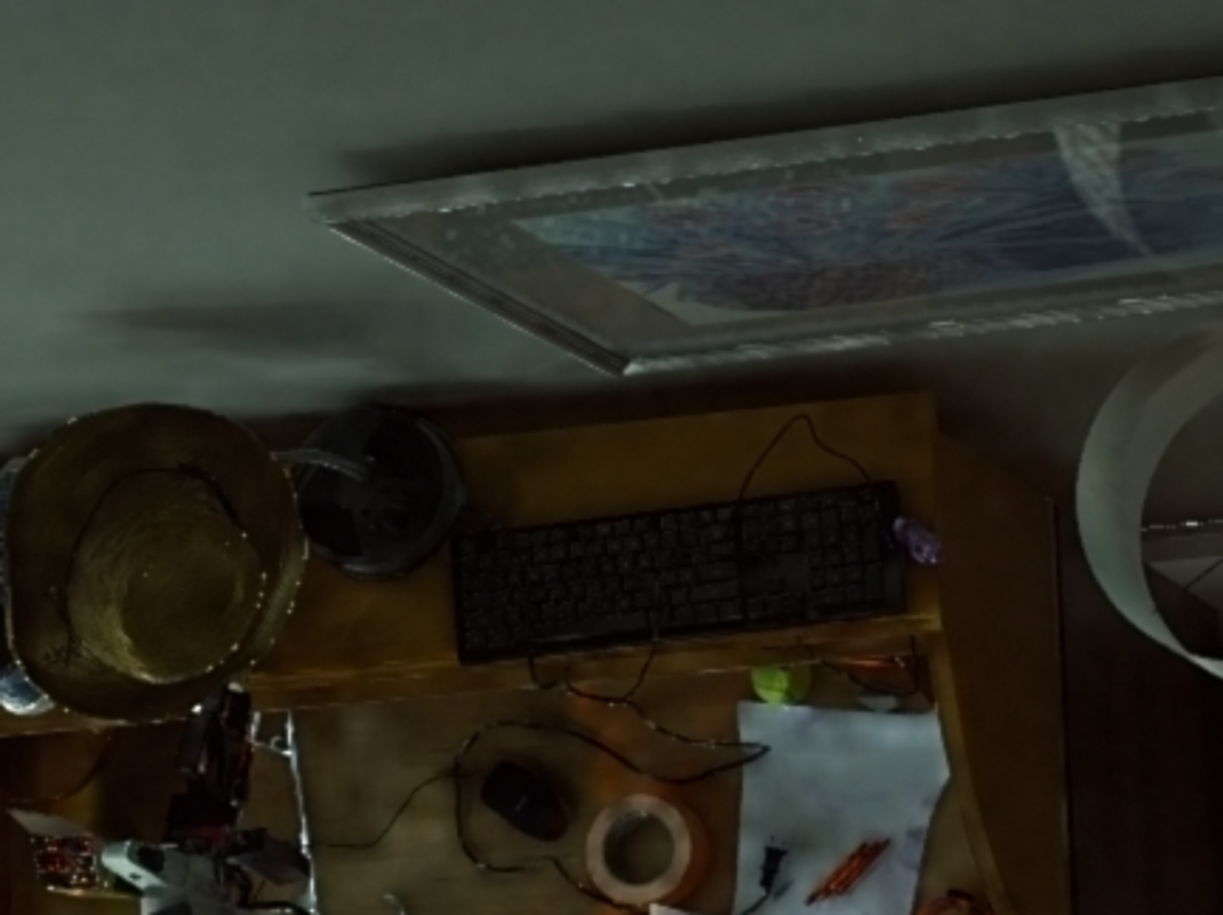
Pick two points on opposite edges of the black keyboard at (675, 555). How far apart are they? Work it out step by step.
True size ≈ 12.9 cm
Edge pixels: (670, 508), (686, 640)
Apparent size = √((686 - 670)² + (640 - 508)²) = 133 px
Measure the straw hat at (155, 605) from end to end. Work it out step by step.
True size ≈ 31.2 cm
Edge pixels: (155, 401), (155, 722)
Apparent size = 722 - 401 = 321 px
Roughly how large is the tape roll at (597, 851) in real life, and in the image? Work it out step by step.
True size ≈ 12.9 cm
Edge pixels: (587, 836), (705, 866)
Apparent size = √((705 - 587)² + (866 - 836)²) = 122 px
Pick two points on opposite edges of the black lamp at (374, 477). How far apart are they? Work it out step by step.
True size ≈ 17.1 cm
Edge pixels: (347, 410), (412, 571)
Apparent size = √((412 - 347)² + (571 - 410)²) = 174 px
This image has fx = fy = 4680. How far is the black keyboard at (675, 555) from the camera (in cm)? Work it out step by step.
Distance from the camera = focal length · true size / apparent size = 4680 · 12.9 / 133 = 453.9 cm
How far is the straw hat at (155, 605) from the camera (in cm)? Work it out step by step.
Distance from the camera = focal length · true size / apparent size = 4680 · 31.2 / 321 = 454.9 cm
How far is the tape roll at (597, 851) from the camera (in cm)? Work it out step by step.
Distance from the camera = focal length · true size / apparent size = 4680 · 12.9 / 122 = 494.9 cm
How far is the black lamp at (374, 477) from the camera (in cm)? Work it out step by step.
Distance from the camera = focal length · true size / apparent size = 4680 · 17.1 / 174 = 459.9 cm
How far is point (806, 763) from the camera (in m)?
4.901
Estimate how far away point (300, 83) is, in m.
3.580
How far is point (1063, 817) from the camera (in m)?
4.817
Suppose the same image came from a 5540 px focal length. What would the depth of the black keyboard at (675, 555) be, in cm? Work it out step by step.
Distance from the camera = focal length · true size / apparent size = 5540 · 12.9 / 133 = 537.3 cm
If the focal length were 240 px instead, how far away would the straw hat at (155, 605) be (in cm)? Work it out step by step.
Distance from the camera = focal length · true size / apparent size = 240 · 31.2 / 321 = 23.3 cm
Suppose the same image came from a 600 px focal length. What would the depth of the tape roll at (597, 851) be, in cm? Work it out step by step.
Distance from the camera = focal length · true size / apparent size = 600 · 12.9 / 122 = 63.4 cm
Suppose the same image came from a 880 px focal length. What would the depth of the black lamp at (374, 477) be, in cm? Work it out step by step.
Distance from the camera = focal length · true size / apparent size = 880 · 17.1 / 174 = 86.5 cm
